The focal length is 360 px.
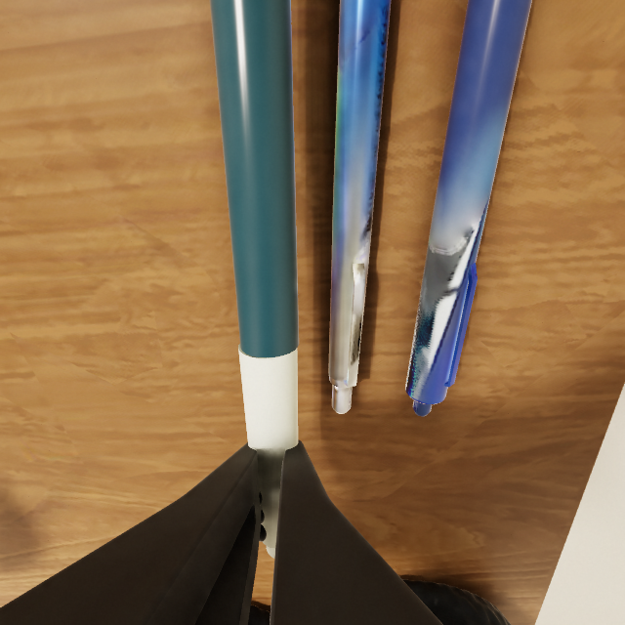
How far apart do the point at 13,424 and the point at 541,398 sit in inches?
7.17

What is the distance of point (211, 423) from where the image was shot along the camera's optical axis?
0.127 m

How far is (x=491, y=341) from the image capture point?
109 millimetres

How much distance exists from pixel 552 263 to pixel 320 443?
0.303 ft

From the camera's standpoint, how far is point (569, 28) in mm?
75

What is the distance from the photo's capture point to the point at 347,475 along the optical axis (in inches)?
5.41

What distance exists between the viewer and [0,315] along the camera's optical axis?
0.357 feet

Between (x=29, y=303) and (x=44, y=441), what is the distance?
2.30 inches

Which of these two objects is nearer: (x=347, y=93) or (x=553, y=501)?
(x=347, y=93)

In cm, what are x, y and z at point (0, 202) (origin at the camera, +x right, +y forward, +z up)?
(-8.0, 9.3, 2.8)

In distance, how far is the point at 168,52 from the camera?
78mm

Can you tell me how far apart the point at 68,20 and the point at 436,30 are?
0.251 ft

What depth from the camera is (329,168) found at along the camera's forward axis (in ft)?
0.289

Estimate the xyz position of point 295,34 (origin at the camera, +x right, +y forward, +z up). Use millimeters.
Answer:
(-4, 76, 58)

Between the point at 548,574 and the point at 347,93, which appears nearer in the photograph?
the point at 347,93

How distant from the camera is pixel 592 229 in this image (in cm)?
9.3

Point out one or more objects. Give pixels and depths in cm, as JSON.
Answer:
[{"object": "blue silver pen", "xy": [367, 44], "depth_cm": 6.9}]

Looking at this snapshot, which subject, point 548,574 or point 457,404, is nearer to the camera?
point 457,404
